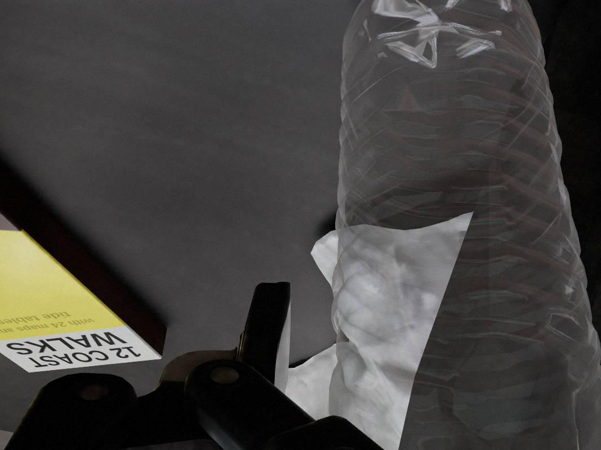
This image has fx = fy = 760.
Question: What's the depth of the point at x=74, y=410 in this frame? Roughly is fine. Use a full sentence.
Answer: The photo places the point at x=74, y=410 at a depth of 11 centimeters.

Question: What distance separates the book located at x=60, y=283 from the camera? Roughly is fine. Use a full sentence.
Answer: The book located at x=60, y=283 appears at a camera distance of 37 centimeters.

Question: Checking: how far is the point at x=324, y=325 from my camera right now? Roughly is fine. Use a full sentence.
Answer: Looking through the camera, the point at x=324, y=325 is about 44 centimeters away.

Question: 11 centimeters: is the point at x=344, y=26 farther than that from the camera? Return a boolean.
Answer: true

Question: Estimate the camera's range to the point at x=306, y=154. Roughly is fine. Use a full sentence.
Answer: The camera is separated from the point at x=306, y=154 by 31 centimeters.

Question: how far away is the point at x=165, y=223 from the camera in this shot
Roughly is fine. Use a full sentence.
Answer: The range from the camera to the point at x=165, y=223 is 36 centimeters.

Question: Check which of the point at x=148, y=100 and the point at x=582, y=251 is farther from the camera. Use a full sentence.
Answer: Of the two, the point at x=148, y=100 and the point at x=582, y=251, the farther is the point at x=148, y=100.

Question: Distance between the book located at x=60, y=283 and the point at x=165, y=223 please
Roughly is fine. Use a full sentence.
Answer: The actual distance between the book located at x=60, y=283 and the point at x=165, y=223 is close to 6 centimeters.

